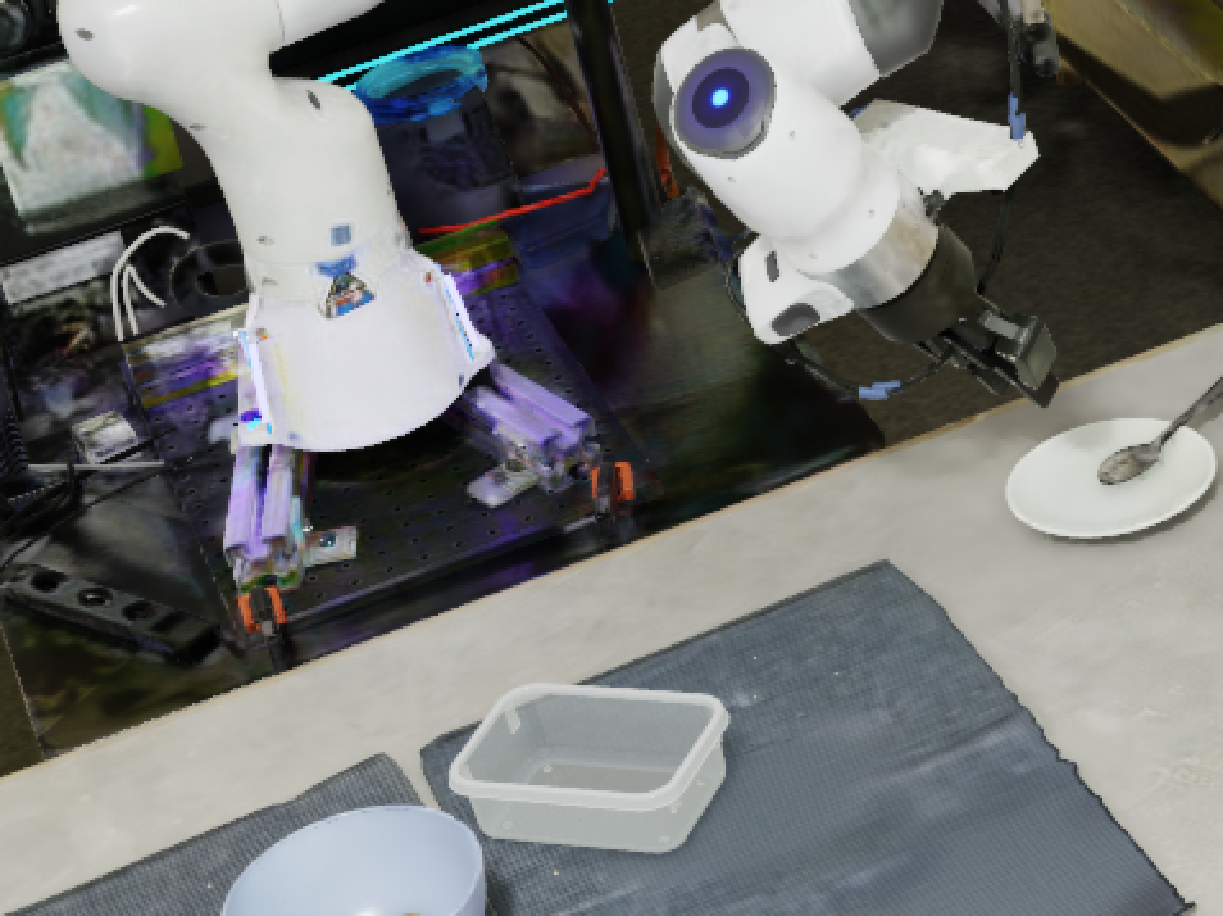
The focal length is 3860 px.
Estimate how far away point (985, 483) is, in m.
2.563
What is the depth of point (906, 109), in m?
2.409
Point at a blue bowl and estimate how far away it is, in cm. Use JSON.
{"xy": [411, 858], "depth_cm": 223.8}
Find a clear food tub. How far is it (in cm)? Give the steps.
Location: (557, 750)
Edges: (456, 757), (725, 776)
Span in pixels = √((725 - 456)² + (776 - 757)²) = 270 px
Physical span ≈ 16.1 cm
Distance = focal length · physical span / span in pixels = 3860 · 16.1 / 270 = 230.2 cm
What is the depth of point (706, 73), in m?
2.241
